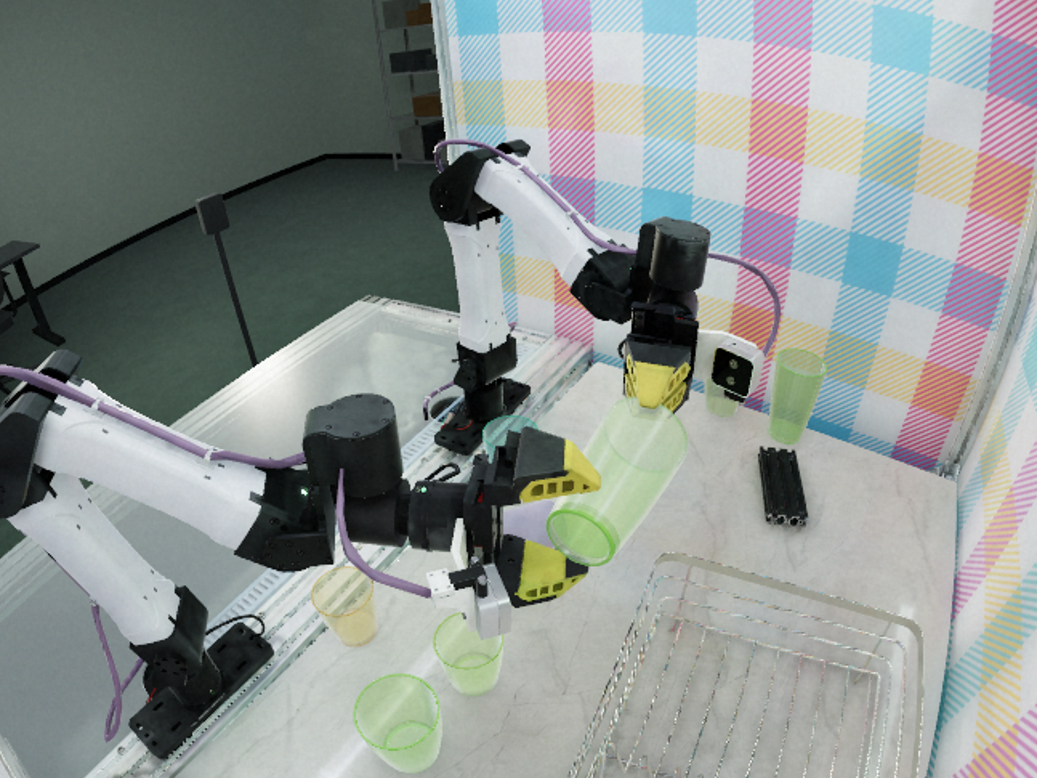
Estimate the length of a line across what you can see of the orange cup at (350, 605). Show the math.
Real size ≈ 9.9 cm
Opposite edges: (327, 571), (373, 639)
Size in pixels = √((373 - 327)² + (639 - 571)²) = 82 px
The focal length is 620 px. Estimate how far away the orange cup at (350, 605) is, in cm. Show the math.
Distance from the camera = focal length · real size / size in pixels = 620 · 9.9 / 82 = 74.9 cm
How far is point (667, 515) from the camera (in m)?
0.83
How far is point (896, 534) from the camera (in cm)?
74.1
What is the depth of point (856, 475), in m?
0.84
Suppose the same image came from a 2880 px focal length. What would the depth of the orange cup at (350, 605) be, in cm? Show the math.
Distance from the camera = focal length · real size / size in pixels = 2880 · 9.9 / 82 = 347.7 cm
